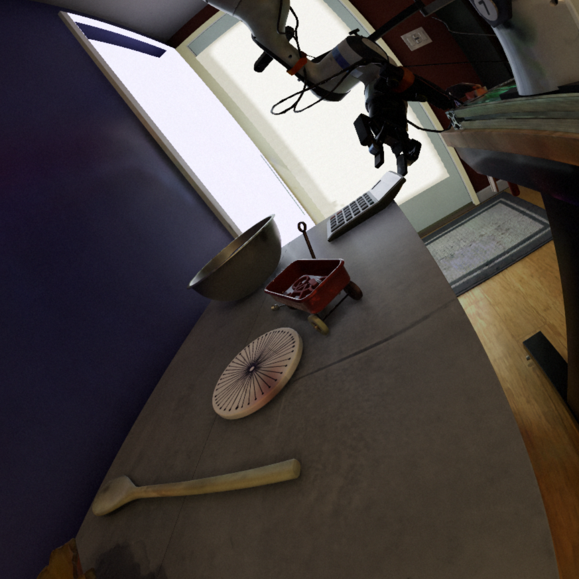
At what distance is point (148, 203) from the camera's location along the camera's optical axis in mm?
686

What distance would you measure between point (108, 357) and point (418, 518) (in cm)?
47.9

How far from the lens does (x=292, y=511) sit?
0.124m

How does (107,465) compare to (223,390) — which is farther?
(107,465)

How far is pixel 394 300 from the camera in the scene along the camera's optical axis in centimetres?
21.9

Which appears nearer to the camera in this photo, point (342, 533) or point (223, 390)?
point (342, 533)

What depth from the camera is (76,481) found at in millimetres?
267

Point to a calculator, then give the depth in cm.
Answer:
(343, 224), 42.1 cm

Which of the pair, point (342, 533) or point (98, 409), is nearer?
point (342, 533)

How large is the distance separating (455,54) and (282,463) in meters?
2.221

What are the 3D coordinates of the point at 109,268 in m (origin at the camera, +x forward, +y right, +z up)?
(0.501, -0.343, 0.042)

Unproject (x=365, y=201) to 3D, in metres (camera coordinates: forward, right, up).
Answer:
(0.435, 0.115, 0.134)

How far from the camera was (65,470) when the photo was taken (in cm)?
26.3

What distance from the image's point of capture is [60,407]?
30.6 centimetres

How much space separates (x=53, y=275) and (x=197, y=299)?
1.131 ft

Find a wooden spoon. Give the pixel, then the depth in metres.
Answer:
(127, 491), 0.212 metres

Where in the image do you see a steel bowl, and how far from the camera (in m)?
(222, 272), 0.430 m

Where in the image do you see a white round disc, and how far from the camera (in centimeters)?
[264,363], 25.5 centimeters

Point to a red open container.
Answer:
[342,278]

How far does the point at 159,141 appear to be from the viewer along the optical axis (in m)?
0.845

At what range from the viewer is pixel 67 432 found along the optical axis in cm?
29.7

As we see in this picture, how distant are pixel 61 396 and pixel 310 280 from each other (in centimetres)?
37.5
